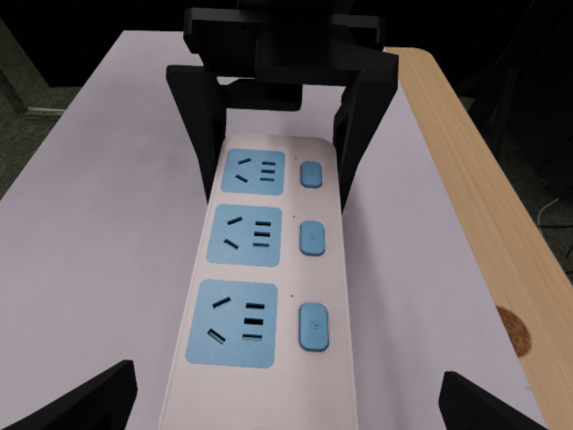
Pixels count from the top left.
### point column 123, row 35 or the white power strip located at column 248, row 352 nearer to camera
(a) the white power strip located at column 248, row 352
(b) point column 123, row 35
a

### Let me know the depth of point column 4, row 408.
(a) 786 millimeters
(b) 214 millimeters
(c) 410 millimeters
b

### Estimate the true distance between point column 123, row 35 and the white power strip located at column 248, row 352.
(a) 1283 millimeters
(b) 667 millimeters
b

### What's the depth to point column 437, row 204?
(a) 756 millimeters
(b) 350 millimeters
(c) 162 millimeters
b

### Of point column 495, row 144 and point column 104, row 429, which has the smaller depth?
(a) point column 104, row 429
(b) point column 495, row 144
a

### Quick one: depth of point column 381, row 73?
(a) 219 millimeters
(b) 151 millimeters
b

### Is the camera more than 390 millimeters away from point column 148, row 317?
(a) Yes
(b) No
b

